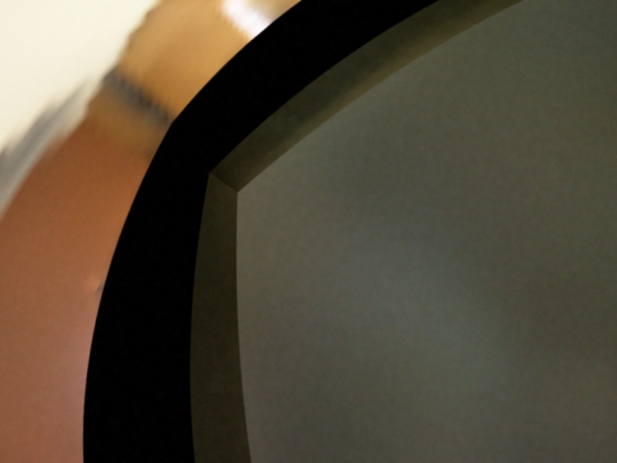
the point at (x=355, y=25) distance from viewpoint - 40.9 cm
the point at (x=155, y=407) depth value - 25.3 cm
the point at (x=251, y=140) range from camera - 43.8 cm
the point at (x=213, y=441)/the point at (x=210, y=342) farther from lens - the point at (x=210, y=342)
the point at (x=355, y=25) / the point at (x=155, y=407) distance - 69.6 cm
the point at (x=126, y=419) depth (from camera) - 29.0 cm
